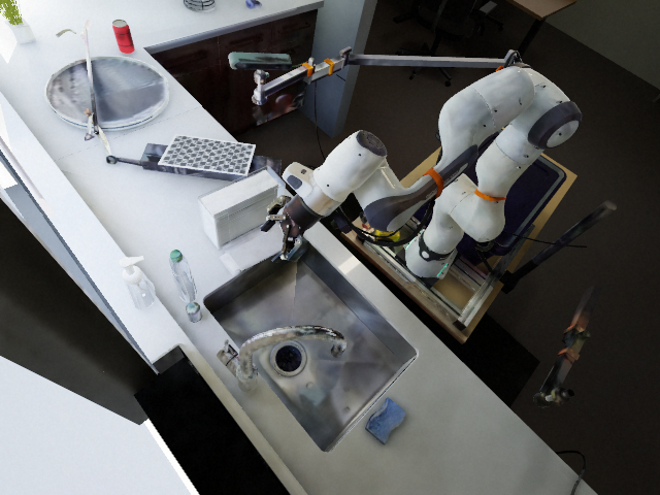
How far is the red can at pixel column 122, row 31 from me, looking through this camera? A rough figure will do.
~1.6 metres
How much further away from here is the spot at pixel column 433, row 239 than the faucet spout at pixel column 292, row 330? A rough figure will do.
~0.5 metres
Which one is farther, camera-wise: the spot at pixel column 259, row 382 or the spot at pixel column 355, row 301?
the spot at pixel column 355, row 301
